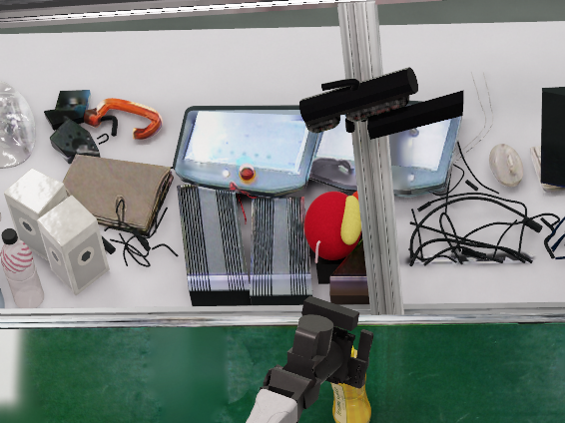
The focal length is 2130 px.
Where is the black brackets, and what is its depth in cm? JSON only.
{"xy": [71, 138], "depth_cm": 457.3}
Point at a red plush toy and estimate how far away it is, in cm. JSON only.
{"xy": [324, 223], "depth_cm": 421.0}
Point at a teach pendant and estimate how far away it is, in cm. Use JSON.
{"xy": [244, 161], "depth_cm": 439.8}
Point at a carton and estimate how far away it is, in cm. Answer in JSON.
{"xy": [63, 241], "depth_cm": 423.4}
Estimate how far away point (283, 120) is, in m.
4.45
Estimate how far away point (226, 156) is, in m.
4.41
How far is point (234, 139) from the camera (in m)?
4.43
